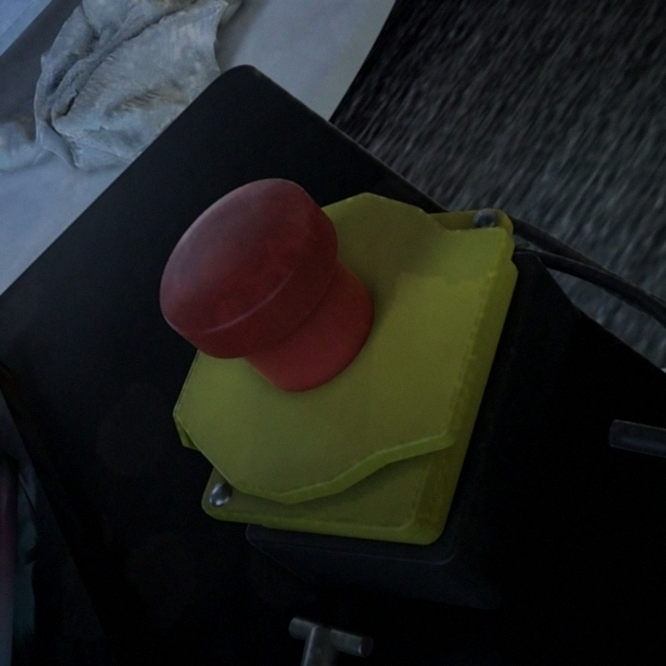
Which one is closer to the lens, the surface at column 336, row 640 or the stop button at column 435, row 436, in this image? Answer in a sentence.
Weighing the surface at column 336, row 640 against the stop button at column 435, row 436 for camera distance, the nearer is the stop button at column 435, row 436.
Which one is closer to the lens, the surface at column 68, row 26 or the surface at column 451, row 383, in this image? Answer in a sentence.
Weighing the surface at column 68, row 26 against the surface at column 451, row 383 for camera distance, the nearer is the surface at column 451, row 383.
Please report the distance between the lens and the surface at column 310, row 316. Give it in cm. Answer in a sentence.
In this image, the depth of the surface at column 310, row 316 is roughly 23.2 cm.
